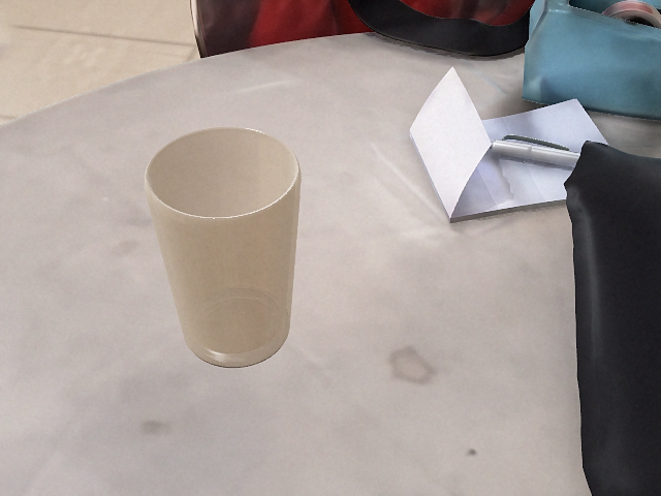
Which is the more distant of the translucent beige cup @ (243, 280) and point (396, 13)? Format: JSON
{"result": "point (396, 13)"}
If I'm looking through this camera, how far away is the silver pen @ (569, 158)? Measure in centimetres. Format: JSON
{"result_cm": 58.1}
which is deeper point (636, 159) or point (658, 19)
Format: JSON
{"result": "point (658, 19)"}
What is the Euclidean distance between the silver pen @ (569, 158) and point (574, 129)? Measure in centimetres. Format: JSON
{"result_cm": 4.2}
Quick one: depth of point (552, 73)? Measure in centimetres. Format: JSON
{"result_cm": 63.0}
